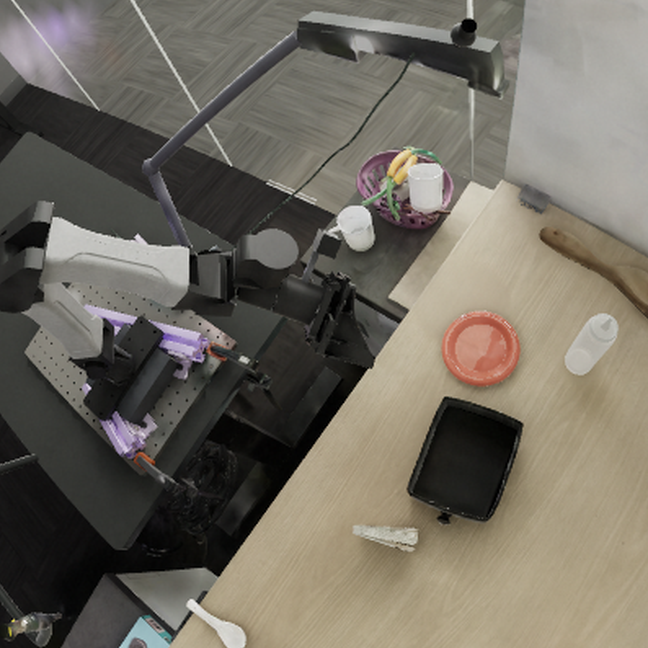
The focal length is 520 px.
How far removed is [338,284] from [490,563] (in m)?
0.493

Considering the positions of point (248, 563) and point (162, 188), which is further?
point (162, 188)

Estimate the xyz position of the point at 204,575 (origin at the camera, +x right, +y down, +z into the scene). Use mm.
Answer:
(-367, 743, 1408)

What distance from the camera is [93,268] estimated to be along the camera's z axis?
55.8cm

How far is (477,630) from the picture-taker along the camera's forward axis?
2.271 feet

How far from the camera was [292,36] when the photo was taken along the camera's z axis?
0.660 m

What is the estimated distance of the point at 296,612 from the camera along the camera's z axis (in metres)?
0.768

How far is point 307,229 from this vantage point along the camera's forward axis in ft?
6.210

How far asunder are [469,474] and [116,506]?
2.105 feet

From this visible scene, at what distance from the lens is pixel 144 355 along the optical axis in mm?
905

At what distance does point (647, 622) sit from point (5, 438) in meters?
2.263

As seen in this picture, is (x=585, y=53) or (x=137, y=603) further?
(x=137, y=603)

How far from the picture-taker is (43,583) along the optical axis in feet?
5.303

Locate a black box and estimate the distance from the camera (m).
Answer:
[462,444], 0.803 m

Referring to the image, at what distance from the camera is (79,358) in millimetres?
764

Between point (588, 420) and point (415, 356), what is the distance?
12.49 inches

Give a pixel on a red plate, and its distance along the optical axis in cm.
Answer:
(488, 363), 84.9 cm

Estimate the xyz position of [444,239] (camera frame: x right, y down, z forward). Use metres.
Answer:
(0.263, -0.188, 1.114)

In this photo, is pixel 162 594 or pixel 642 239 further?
pixel 162 594
